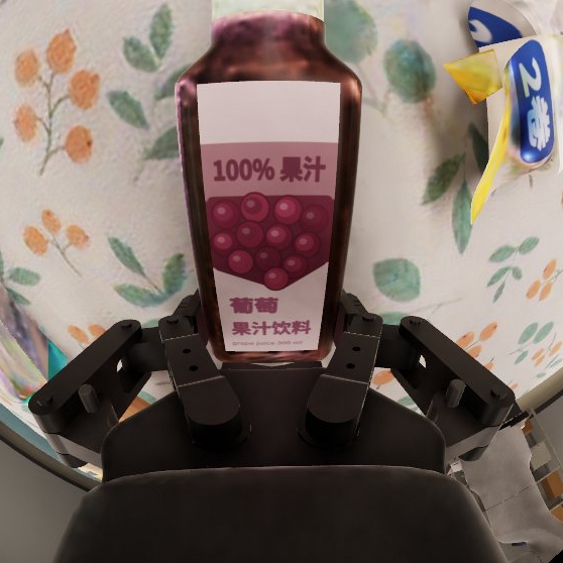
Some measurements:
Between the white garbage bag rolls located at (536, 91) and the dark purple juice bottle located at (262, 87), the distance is 4 in.
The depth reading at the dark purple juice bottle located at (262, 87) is 3 in.
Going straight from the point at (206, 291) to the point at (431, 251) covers 5 in.
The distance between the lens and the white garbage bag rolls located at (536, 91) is 3 in.
